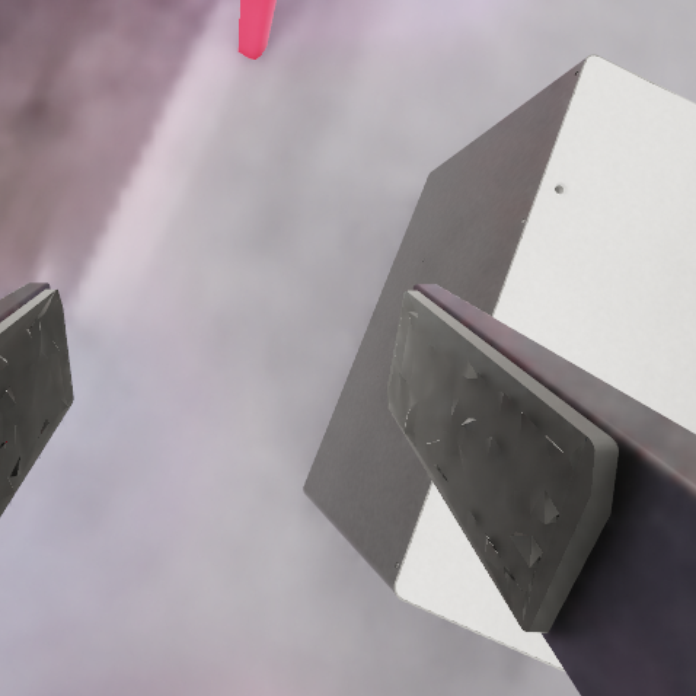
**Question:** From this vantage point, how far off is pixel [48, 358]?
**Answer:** About 6.1 centimetres.

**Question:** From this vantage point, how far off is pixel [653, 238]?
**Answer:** About 51.5 centimetres.

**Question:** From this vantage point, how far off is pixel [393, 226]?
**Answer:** About 77.6 centimetres.

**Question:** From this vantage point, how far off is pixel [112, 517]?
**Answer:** About 58.5 centimetres.

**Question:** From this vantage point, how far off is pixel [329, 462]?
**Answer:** About 60.6 centimetres.

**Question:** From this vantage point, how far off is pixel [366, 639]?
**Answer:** About 74.1 centimetres.

